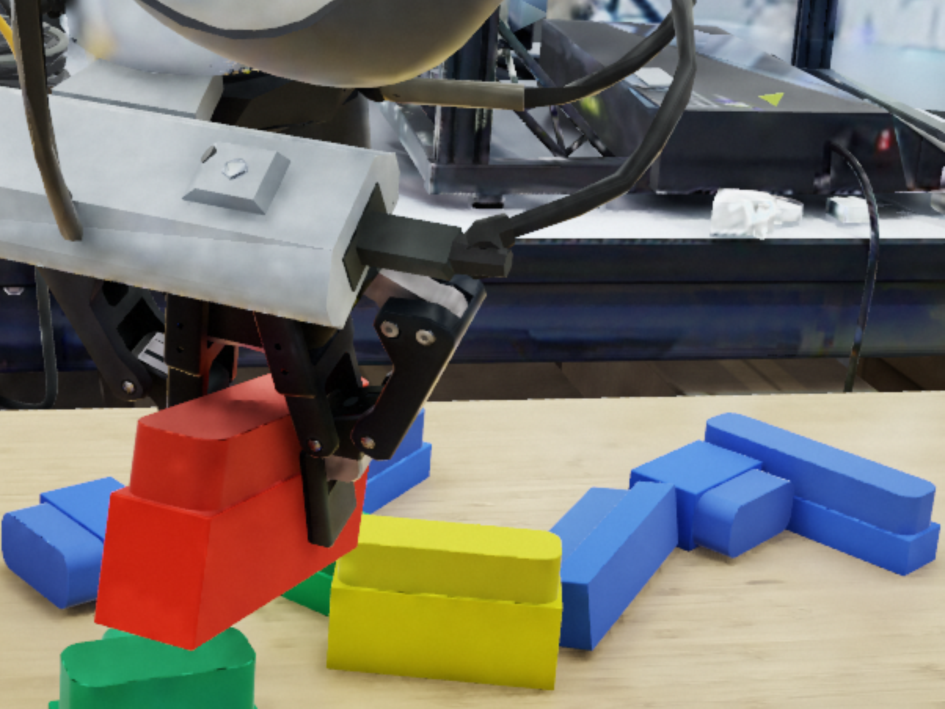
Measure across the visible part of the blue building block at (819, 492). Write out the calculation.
Physical size ≈ 4.8 cm
Edges: (804, 536), (835, 448)
Apparent size = √((835 - 804)² + (536 - 448)²) = 93 px
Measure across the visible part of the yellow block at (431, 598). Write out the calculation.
Physical size ≈ 9.5 cm
Edges: (331, 589), (561, 611)
Apparent size = √((561 - 331)² + (611 - 589)²) = 231 px
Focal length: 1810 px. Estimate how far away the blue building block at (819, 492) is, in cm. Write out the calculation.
Depth = focal length · physical size / apparent size = 1810 · 4.8 / 93 = 93.4 cm
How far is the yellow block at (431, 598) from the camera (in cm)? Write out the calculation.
Depth = focal length · physical size / apparent size = 1810 · 9.5 / 231 = 74.4 cm
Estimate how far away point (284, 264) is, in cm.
38.5
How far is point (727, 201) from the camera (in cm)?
118.6
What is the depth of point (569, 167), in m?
1.244
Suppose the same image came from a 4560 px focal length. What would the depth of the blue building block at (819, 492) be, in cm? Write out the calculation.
Depth = focal length · physical size / apparent size = 4560 · 4.8 / 93 = 235.4 cm
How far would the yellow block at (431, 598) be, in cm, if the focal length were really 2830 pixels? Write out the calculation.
Depth = focal length · physical size / apparent size = 2830 · 9.5 / 231 = 116.4 cm
